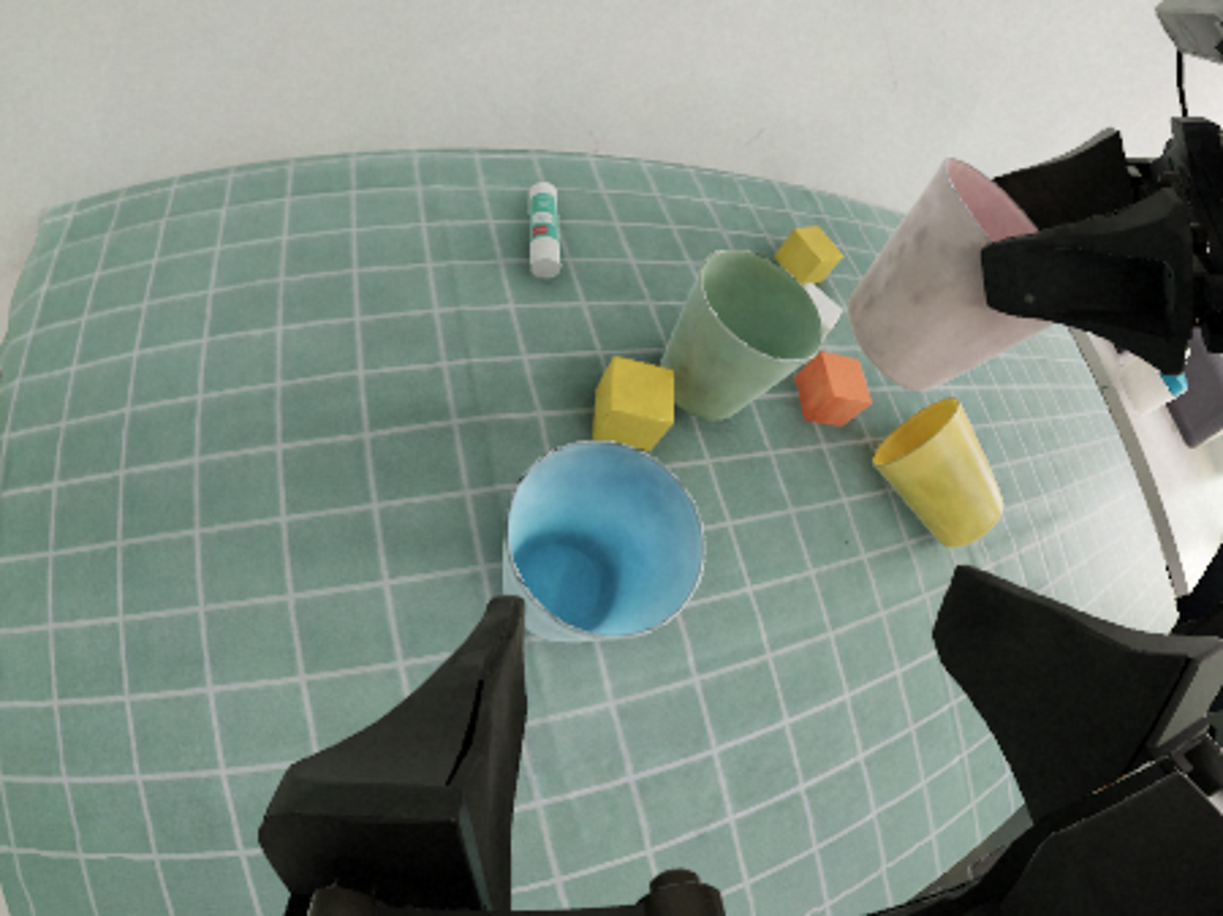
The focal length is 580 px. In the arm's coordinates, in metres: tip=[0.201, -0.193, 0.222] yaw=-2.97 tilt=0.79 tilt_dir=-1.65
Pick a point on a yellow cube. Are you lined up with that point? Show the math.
Yellow cube: at (642, 422)
Spot straight below the gripper: (576, 676)
Error right in the picture: about 0.032 m
Error up in the picture: about 0.126 m
Picture right, in the arm's axes = (cos(yaw), sin(yaw)) = (cos(-2.97), sin(-2.97)) = (-0.985, -0.171)
Picture up, in the arm's axes = (-sin(yaw), cos(yaw)) = (0.171, -0.985)
Move = error right * picture right + error up * picture up = 0.032 * (-0.985, -0.171) + 0.126 * (0.171, -0.985) = (-0.010, -0.130) m
Goal = tip + move = (0.201, -0.193) + (-0.010, -0.130) = (0.191, -0.323) m
Distance to move = sqrt((-0.010)^2 + (-0.130)^2) = 0.130 m
Lined up (within 0.02 m)? 0.130 >= 0.02, so no
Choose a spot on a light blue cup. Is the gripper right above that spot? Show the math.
Light blue cup: at (588, 577)
Spot straight below the gripper: (576, 676)
Error right in the picture: about 0.007 m
Error up in the picture: about 0.050 m
Picture right, in the arm's axes = (cos(yaw), sin(yaw)) = (cos(-2.97), sin(-2.97)) = (-0.985, -0.171)
Picture up, in the arm's axes = (-sin(yaw), cos(yaw)) = (0.171, -0.985)
Move = error right * picture right + error up * picture up = 0.007 * (-0.985, -0.171) + 0.050 * (0.171, -0.985) = (0.002, -0.050) m
Goal = tip + move = (0.201, -0.193) + (0.002, -0.050) = (0.203, -0.243) m
Distance to move = sqrt(0.002^2 + (-0.050)^2) = 0.050 m
Lined up (within 0.02 m)? 0.050 >= 0.02, so no
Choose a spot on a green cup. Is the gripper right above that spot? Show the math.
Green cup: at (743, 360)
Spot straight below the gripper: (576, 676)
Error right in the picture: about 0.070 m
Error up in the picture: about 0.142 m
Picture right, in the arm's axes = (cos(yaw), sin(yaw)) = (cos(-2.97), sin(-2.97)) = (-0.985, -0.171)
Picture up, in the arm's axes = (-sin(yaw), cos(yaw)) = (0.171, -0.985)
Move = error right * picture right + error up * picture up = 0.070 * (-0.985, -0.171) + 0.142 * (0.171, -0.985) = (-0.045, -0.152) m
Goal = tip + move = (0.201, -0.193) + (-0.045, -0.152) = (0.156, -0.345) m
Distance to move = sqrt((-0.045)^2 + (-0.152)^2) = 0.159 m
Lined up (within 0.02 m)? 0.159 >= 0.02, so no
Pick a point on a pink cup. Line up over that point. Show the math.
Pink cup: at (944, 303)
Spot straight below the gripper: (576, 676)
Error right in the picture: about 0.097 m
Error up in the picture: about 0.106 m
Picture right, in the arm's axes = (cos(yaw), sin(yaw)) = (cos(-2.97), sin(-2.97)) = (-0.985, -0.171)
Picture up, in the arm's axes = (-sin(yaw), cos(yaw)) = (0.171, -0.985)
Move = error right * picture right + error up * picture up = 0.097 * (-0.985, -0.171) + 0.106 * (0.171, -0.985) = (-0.077, -0.121) m
Goal = tip + move = (0.201, -0.193) + (-0.077, -0.121) = (0.124, -0.314) m
Distance to move = sqrt((-0.077)^2 + (-0.121)^2) = 0.143 m
Lined up before moving (within 0.02 m)? 0.143 >= 0.02, so no
